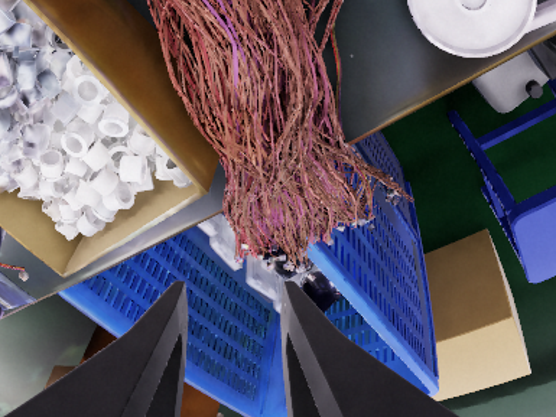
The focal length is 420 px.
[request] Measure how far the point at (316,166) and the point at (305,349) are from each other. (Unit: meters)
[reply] 0.291 meters
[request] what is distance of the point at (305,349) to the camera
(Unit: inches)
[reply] 3.2 inches
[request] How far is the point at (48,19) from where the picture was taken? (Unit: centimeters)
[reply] 20.1 centimeters
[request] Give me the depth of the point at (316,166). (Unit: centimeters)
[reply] 36.2 centimeters
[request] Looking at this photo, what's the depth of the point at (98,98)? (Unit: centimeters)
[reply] 25.7 centimeters
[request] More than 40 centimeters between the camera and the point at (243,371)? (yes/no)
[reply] Yes
